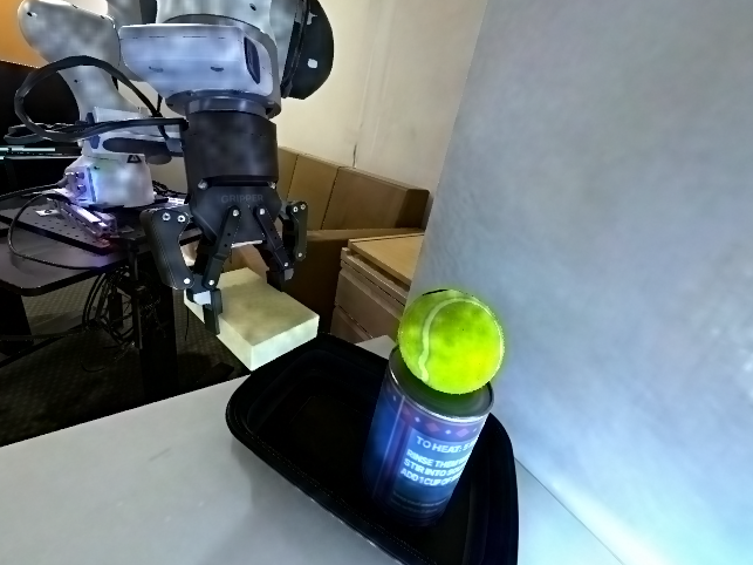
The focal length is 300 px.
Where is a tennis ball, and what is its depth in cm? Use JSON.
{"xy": [465, 333], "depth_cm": 17.3}
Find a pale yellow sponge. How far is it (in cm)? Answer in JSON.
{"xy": [276, 320], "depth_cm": 24.1}
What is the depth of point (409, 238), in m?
1.047
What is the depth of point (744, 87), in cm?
16.5
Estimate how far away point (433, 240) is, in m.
0.355
